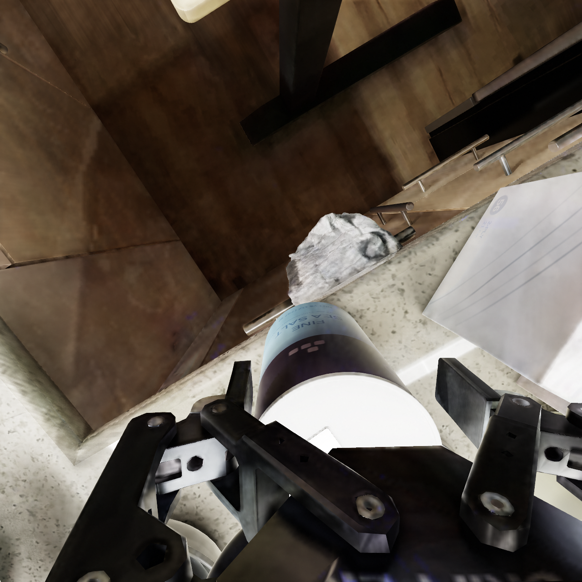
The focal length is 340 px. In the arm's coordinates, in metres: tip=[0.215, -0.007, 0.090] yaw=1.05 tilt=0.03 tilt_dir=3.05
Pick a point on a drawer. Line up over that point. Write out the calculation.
Drawer: at (553, 147)
Going straight down, the gripper lands at: (317, 312)
Error right in the image: about 0.244 m
Error up in the image: about 0.146 m
Image right, in the arm's axes = (cos(yaw), sin(yaw)) = (cos(1.05), sin(1.05)) = (0.498, 0.867)
Image up, in the arm's axes = (-sin(yaw), cos(yaw)) = (-0.867, 0.498)
Move = error right * image right + error up * image up = 0.244 * (0.498, 0.867) + 0.146 * (-0.867, 0.498) = (-0.005, 0.284) m
Goal = tip + move = (0.215, -0.007) + (-0.005, 0.284) = (0.210, 0.277) m
Length of the move = sqrt((-0.005)^2 + 0.284^2) = 0.284 m
Already lined up (within 0.02 m)? 0.284 >= 0.02, so no
